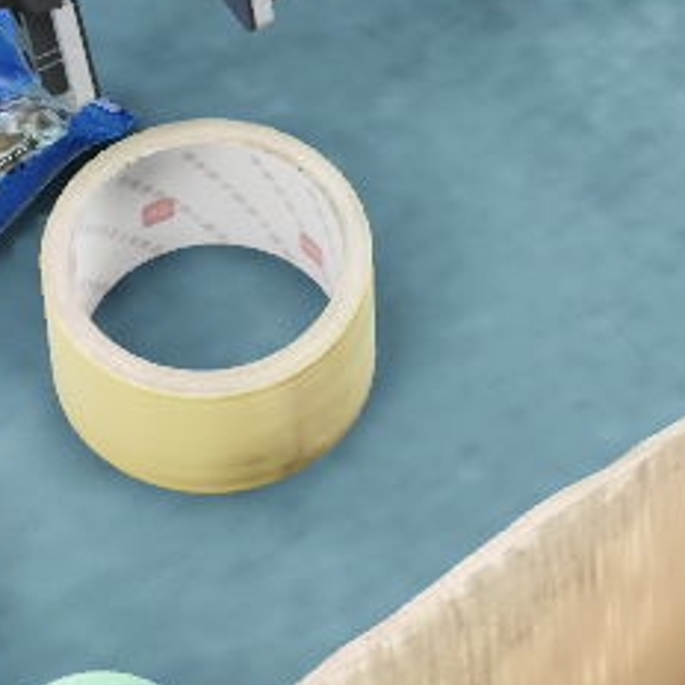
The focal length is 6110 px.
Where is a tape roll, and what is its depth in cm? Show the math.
Location: (131, 411)
Edges: (199, 118), (217, 492)
Span in the image = sqrt((217 - 199)**2 + (492 - 118)**2) = 374 px
Real span ~ 10.4 cm
Depth = focal length * real span / span in the image = 6110 * 10.4 / 374 = 169.9 cm
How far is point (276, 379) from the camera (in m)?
1.654
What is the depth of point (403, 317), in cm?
172.4
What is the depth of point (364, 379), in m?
1.700
